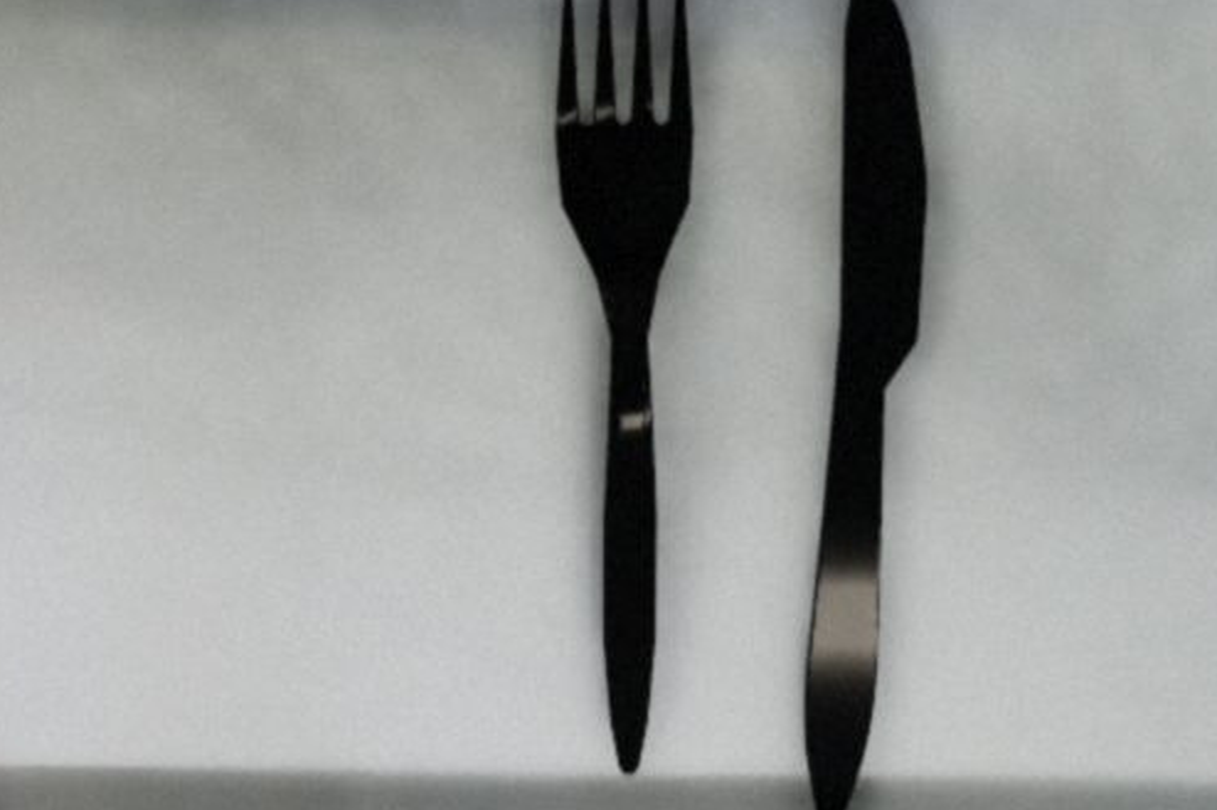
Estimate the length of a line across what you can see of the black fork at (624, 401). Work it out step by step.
Actual size ≈ 12.2 cm
Edge pixels: (624, 125), (624, 774)
Size in pixels = 774 − 125 = 649 px
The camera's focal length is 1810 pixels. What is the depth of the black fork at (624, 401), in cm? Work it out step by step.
Distance from the camera = focal length × actual size / size in pixels = 1810 × 12.2 / 649 = 34.0 cm
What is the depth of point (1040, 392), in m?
0.326
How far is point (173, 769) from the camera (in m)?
0.351
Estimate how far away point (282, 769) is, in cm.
35.1
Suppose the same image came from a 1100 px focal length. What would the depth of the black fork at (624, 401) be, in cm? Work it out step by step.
Distance from the camera = focal length × actual size / size in pixels = 1100 × 12.2 / 649 = 20.7 cm
